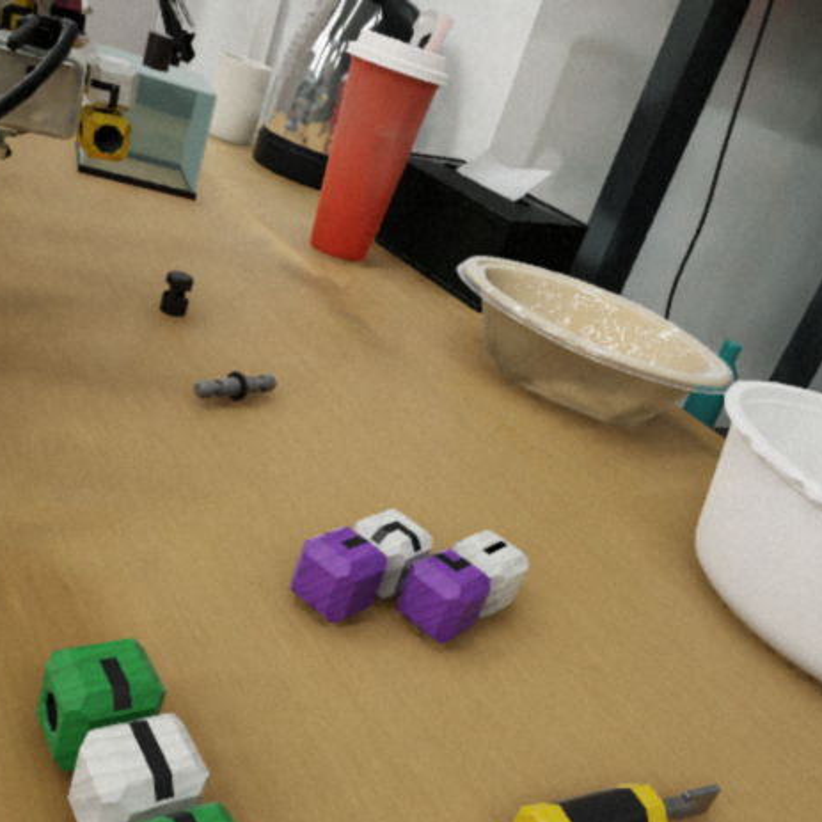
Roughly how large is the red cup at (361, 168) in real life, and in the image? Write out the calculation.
Actual size ≈ 16.8 cm
Edges: (331, 255), (395, 71)
Apparent size = √((395 - 331)² + (255 - 71)²) = 195 px
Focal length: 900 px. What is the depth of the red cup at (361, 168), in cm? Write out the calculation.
Distance = focal length × actual size / apparent size = 900 × 16.8 / 195 = 77.5 cm
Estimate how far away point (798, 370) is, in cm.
141.6
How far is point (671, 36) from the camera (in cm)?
96.9
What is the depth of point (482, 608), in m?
0.375
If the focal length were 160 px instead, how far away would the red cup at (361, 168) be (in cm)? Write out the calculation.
Distance = focal length × actual size / apparent size = 160 × 16.8 / 195 = 13.8 cm
